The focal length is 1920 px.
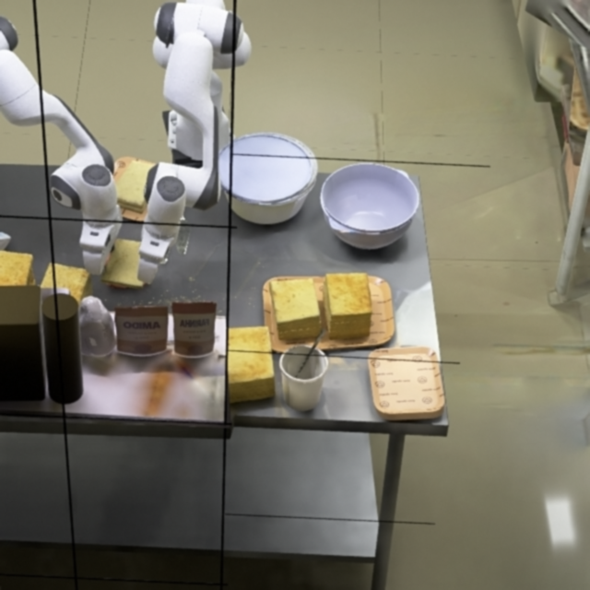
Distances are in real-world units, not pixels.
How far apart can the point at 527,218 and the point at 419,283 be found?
4.844ft

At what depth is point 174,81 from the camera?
4625 mm

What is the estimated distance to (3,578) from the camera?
17.356 feet

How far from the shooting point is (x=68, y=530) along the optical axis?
16.824ft

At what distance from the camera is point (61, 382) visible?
4227mm

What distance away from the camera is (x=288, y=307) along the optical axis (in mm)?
4790

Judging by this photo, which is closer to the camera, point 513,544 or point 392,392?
point 392,392

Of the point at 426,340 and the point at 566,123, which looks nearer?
the point at 426,340

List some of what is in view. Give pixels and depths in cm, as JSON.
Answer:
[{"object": "lavender bowl", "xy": [384, 214], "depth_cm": 513.4}]

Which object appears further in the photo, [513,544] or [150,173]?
[513,544]

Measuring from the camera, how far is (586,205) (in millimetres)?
5928

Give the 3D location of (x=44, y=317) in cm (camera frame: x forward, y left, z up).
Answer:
(414.6, 54.0, -4.9)

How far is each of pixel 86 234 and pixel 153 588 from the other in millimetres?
1139

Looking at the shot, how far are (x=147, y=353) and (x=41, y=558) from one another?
1.15m

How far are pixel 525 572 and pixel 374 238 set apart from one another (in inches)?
40.79

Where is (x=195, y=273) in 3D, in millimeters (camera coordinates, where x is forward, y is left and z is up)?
(4971, 257, 56)

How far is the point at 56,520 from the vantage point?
5.15 m

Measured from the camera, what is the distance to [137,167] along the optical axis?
518.3cm
